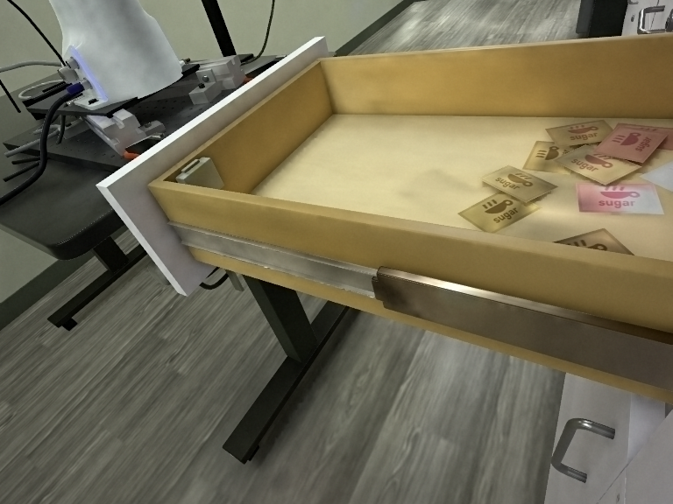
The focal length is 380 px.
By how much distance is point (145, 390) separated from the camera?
1.178 metres

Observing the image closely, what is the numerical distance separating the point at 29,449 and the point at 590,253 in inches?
59.00

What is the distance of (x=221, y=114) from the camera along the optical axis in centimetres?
43.6

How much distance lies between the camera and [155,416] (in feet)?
3.616

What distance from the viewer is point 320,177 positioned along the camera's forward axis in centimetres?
47.2

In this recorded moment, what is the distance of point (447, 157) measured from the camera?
1.447 feet

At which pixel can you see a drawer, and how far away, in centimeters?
[339, 180], 45.6 centimeters

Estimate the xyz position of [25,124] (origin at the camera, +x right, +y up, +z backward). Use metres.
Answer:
(-0.715, 0.293, -0.876)

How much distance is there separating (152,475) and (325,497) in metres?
0.464

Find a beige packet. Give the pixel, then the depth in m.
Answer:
(523, 182), 0.367 m

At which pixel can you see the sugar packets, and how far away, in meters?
[631,140], 0.369 meters

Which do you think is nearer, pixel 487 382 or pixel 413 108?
pixel 413 108

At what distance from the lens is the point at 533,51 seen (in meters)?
0.417

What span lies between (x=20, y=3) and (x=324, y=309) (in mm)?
1604

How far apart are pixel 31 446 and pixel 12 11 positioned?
151.5cm

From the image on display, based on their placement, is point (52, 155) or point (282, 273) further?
point (52, 155)

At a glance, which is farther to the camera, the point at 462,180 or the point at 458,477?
the point at 458,477

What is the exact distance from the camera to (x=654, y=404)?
0.850 ft

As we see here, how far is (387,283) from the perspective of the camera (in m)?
0.273

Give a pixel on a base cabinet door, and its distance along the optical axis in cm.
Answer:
(616, 493), 24.3 cm

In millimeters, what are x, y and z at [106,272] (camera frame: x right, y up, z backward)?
(-939, -84, -1554)
